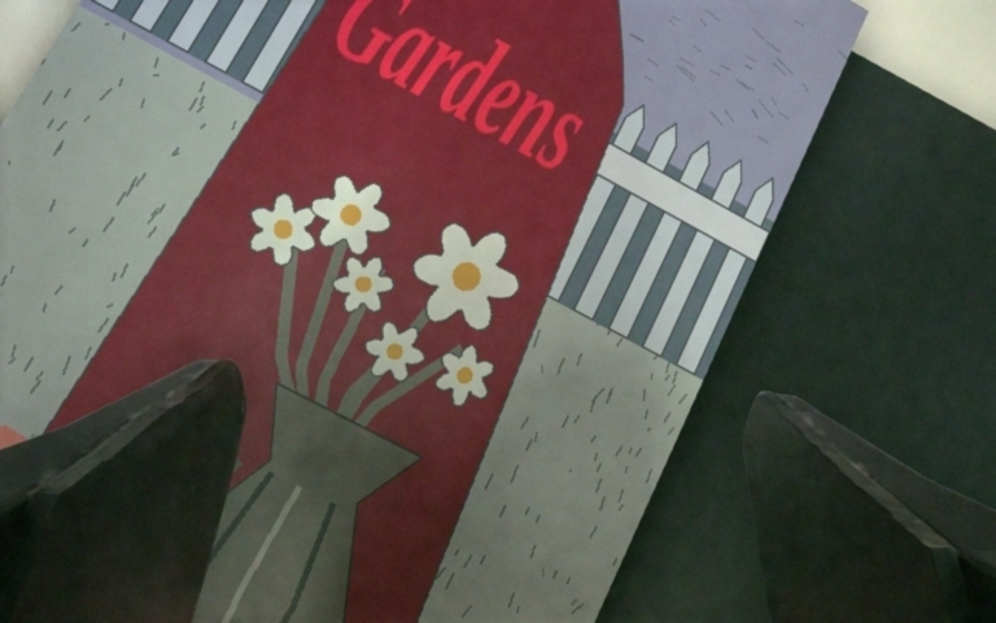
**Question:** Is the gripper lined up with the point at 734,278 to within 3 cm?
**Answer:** No.

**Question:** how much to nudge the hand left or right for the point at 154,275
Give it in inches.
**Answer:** Left 2.3 in.

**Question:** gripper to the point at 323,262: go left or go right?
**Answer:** Left.

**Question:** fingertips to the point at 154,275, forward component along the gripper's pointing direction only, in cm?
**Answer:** Roughly 2.4 cm.

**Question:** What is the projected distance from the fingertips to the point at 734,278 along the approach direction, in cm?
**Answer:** Roughly 3.9 cm.

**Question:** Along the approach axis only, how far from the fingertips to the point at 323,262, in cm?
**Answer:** Roughly 3.0 cm.

